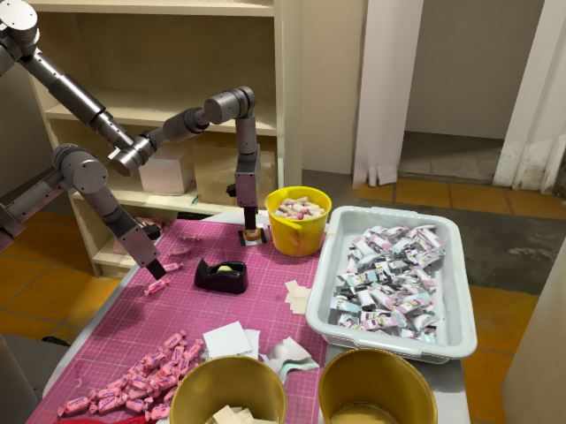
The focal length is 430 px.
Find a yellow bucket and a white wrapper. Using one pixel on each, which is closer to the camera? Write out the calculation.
Yellow bucket: pixel (304, 239), depth ~ 98.9 cm
White wrapper: pixel (229, 344), depth ~ 71.5 cm
Depths: 71.5 < 98.9
Closer to the camera: white wrapper
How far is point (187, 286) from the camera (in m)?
0.946
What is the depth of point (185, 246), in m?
1.066
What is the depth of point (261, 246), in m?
1.064
